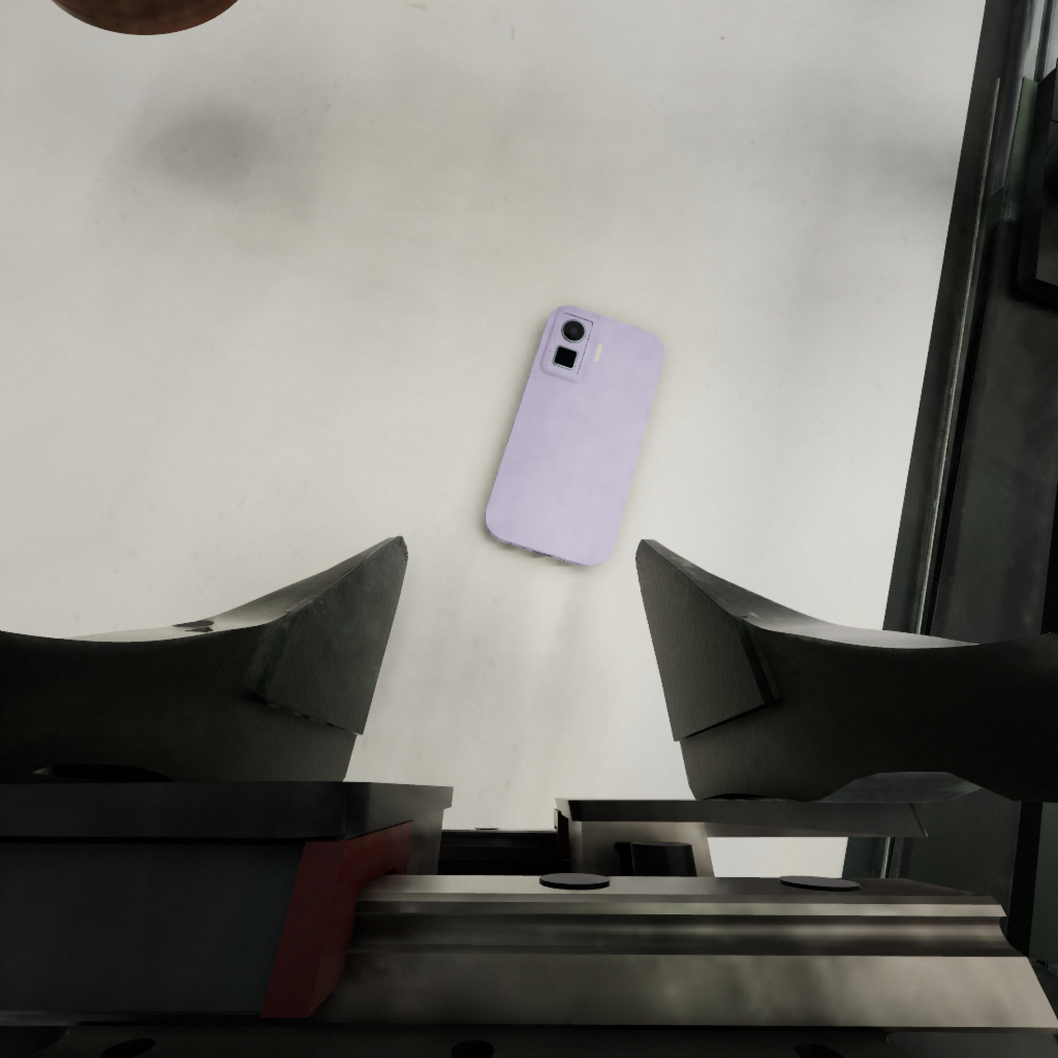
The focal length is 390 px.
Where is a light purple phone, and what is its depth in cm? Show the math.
Location: (588, 372)
Endpoints: (541, 554), (614, 319)
Apparent size = sqrt((614 - 541)^2 + (554 - 319)^2) = 246 px
Real size ≈ 15.2 cm
Distance from the camera = focal length * real size / apparent size = 390 * 15.2 / 246 = 24.1 cm
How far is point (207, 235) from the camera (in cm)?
24.1
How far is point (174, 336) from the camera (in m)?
0.231
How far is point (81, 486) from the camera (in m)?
0.216
